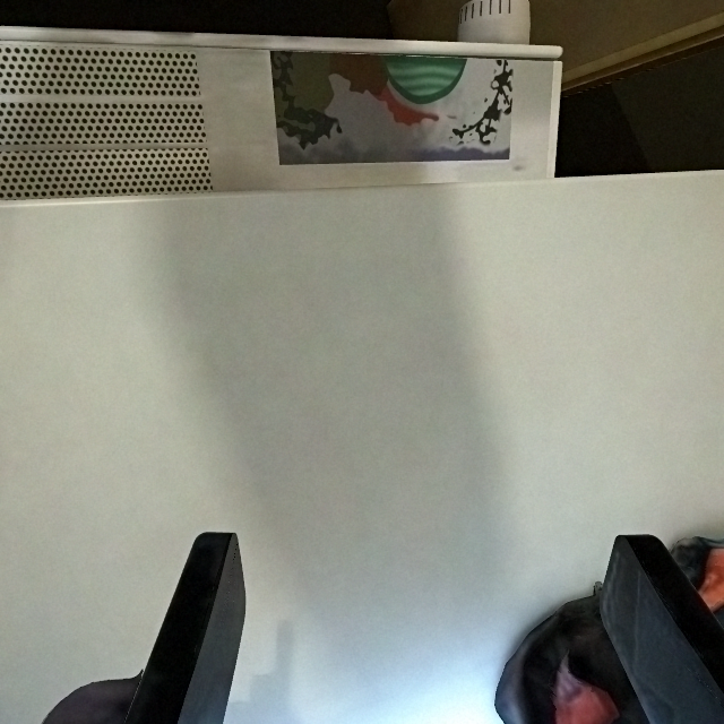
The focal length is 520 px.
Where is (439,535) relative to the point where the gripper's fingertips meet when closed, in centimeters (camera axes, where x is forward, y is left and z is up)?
(21.4, -3.6, -7.0)

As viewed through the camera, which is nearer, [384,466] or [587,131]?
[384,466]

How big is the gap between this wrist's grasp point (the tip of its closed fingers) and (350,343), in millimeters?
171

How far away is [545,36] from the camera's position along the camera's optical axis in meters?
0.64

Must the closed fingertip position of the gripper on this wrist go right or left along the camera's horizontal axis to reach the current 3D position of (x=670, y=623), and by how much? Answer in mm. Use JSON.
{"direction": "right", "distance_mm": 35}

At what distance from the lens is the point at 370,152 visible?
0.41 m

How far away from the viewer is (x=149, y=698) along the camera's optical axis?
0.07 m

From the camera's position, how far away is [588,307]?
1.030 ft

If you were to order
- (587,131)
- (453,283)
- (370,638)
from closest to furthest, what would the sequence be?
(453,283)
(370,638)
(587,131)

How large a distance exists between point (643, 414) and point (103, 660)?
35.6cm

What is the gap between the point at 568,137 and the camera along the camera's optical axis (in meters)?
1.16

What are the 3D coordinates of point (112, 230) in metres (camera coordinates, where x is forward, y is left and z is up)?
(0.222, 0.107, 0.056)

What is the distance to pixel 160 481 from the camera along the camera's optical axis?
0.839 feet

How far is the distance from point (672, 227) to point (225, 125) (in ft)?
1.01

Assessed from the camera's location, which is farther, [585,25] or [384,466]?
[585,25]

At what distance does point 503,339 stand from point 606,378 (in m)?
0.09

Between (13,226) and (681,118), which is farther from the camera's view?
(681,118)

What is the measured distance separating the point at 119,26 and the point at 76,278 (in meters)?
0.85

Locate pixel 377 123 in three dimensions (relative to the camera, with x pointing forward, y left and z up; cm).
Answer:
(40.8, -1.2, 18.8)

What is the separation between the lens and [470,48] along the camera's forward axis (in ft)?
1.36

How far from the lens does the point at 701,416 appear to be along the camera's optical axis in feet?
1.22

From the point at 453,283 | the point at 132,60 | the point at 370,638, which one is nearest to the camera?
the point at 453,283

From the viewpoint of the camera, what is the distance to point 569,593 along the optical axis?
0.37m

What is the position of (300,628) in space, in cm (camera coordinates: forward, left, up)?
(30.5, 3.6, -15.7)

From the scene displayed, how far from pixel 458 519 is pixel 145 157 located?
0.33m

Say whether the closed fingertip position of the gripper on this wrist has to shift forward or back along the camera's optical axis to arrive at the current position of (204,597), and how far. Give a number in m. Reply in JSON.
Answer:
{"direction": "back", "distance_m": 0.026}

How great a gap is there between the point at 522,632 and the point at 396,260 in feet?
0.92
